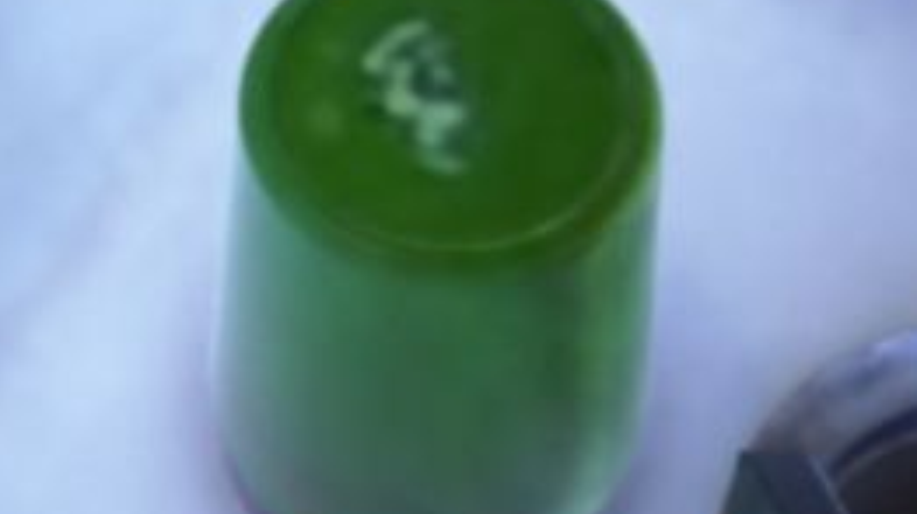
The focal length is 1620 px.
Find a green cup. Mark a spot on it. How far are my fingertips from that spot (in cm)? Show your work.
Where the fingertips would meet: pixel (304, 474), depth: about 16.9 cm
Green cup: pixel (351, 358), depth: about 21.9 cm
Ahead = object depth - fingertip depth = 21.9 - 16.9 = 5.0 cm
Right of the fingertips: about 0.5 cm
Down from the fingertips: about -0.5 cm
Total distance = sqrt(ahead^2 + right^2 + down^2) = sqrt(5.0^2 + 0.5^2 + (-0.5)^2) = 5.0 cm
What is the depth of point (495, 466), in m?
0.24
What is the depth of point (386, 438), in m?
0.23
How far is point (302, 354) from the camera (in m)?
0.23
